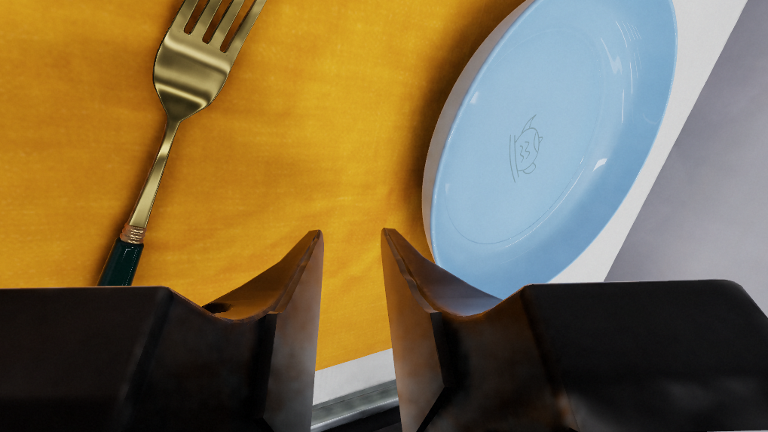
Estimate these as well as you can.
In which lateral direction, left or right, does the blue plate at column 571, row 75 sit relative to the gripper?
I'd say right.
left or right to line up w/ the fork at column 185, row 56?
Easy: left.
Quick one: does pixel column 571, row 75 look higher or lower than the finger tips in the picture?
In the picture, pixel column 571, row 75 appears higher than the finger tips.
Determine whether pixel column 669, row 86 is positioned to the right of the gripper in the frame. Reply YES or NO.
YES.
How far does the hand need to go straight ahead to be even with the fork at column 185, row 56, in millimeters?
Around 46 mm forward.
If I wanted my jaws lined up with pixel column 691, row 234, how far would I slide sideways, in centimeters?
From here, 34.4 cm to the right.
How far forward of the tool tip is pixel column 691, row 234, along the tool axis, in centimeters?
About 13.8 cm, forward only.
